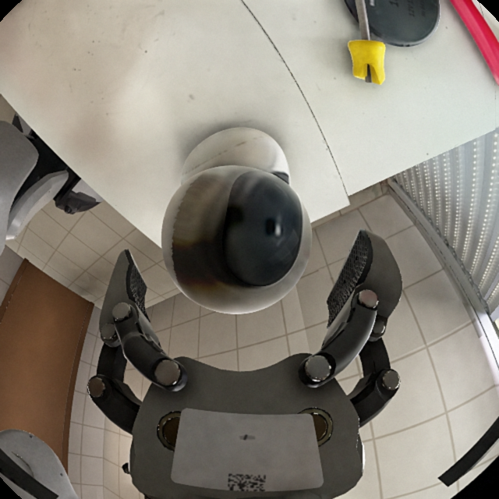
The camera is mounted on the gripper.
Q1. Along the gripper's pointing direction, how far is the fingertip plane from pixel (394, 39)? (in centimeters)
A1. Approximately 6.7 centimeters.

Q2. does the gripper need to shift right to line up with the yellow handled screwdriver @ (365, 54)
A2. yes

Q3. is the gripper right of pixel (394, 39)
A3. no

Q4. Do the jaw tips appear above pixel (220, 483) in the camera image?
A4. Yes.

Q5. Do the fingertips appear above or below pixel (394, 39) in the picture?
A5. In the picture, the fingertips are below pixel (394, 39).

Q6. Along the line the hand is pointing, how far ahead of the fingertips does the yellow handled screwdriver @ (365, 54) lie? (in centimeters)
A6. Around 5.1 centimeters to go.

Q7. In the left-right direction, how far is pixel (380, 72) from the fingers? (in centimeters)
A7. About 8.9 centimeters right, I think.

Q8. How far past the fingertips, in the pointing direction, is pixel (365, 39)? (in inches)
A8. Looks like 2.3 inches.

